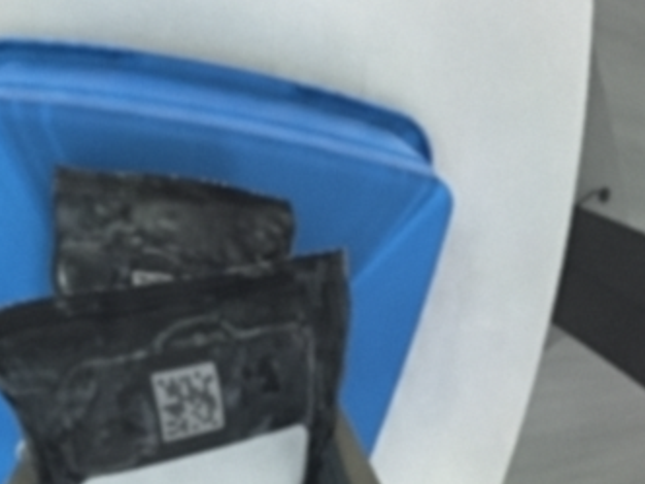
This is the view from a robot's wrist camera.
Seen from the camera, the spot at (185, 440) lies at a depth of 4.5 inches.
The black packet at (204, 378) sits 4.5 inches from the camera.
Seen from the camera, the spot at (544, 152) lies at a depth of 13.7 inches.
The distance from the spot at (511, 416) to the black packet at (204, 378) is 13.5 inches.
Seen from the camera, the spot at (511, 416) lies at a depth of 15.8 inches.
The spot at (420, 82) is at a depth of 12.1 inches.
